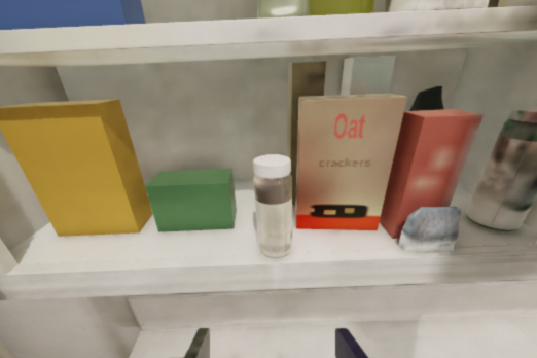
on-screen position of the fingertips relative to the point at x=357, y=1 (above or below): Below.
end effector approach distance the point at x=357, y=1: 110 mm.
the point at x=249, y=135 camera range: 521 mm.
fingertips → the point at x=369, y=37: 265 mm.
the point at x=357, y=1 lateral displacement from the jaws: Right: 101 mm.
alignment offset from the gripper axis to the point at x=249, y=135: Left: 31 mm / up: 241 mm.
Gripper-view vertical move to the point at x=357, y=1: Up.
